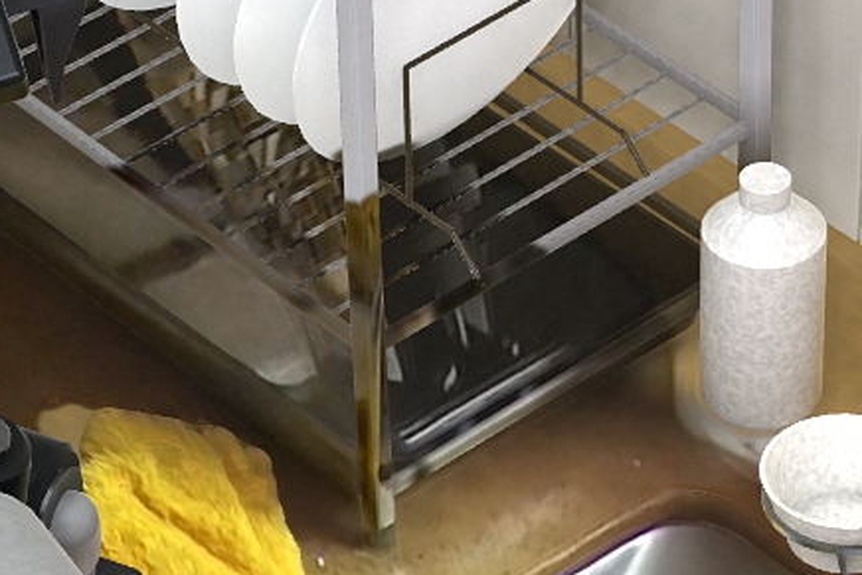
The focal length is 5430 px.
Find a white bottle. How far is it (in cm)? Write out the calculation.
Location: (756, 289)
Opposite edges: (699, 311), (824, 311)
Size in the image = 824 - 699 = 125 px
Physical size: about 5.7 cm
Depth = focal length * physical size / size in the image = 5430 * 5.7 / 125 = 247.6 cm
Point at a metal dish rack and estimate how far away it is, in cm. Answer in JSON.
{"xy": [370, 338], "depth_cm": 242.1}
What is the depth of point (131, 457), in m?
2.486
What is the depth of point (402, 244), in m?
2.666
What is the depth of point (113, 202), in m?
2.705
